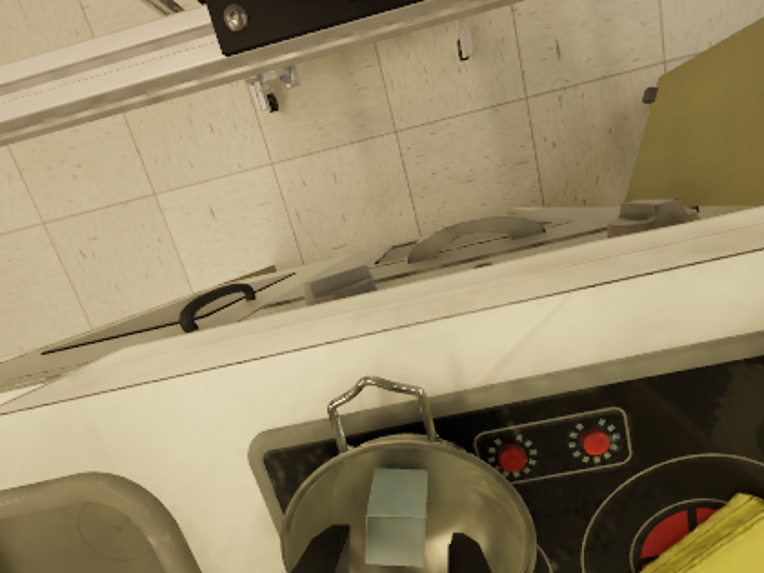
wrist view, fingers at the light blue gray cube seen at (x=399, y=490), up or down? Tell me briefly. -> Up.
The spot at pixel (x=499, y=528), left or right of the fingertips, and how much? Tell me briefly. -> Close to 4.2 cm to the right.
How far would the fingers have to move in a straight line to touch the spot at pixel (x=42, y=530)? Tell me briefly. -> That's about 32.1 cm.
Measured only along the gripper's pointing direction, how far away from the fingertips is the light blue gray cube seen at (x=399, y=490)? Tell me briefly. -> About 1.5 cm.
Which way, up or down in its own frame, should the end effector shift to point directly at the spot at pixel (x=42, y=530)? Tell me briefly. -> The gripper should go down.
